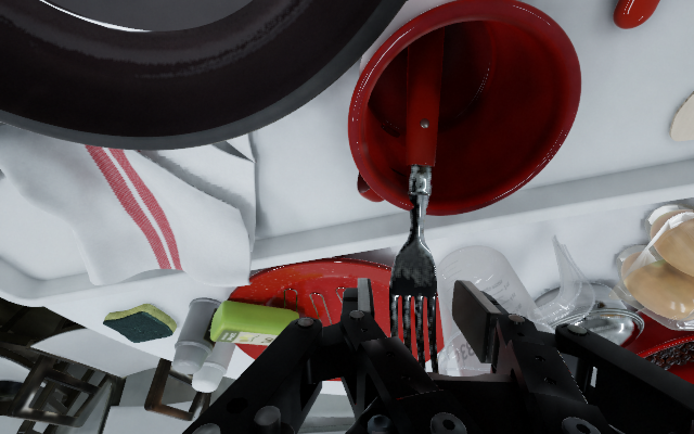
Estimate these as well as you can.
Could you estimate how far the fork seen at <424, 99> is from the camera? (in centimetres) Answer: 15.5 centimetres
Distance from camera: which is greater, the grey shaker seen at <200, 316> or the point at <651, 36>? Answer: the grey shaker seen at <200, 316>
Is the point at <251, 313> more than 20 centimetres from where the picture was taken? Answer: yes
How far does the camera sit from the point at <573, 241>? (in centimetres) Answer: 28.8 centimetres
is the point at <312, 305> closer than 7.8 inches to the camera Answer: no
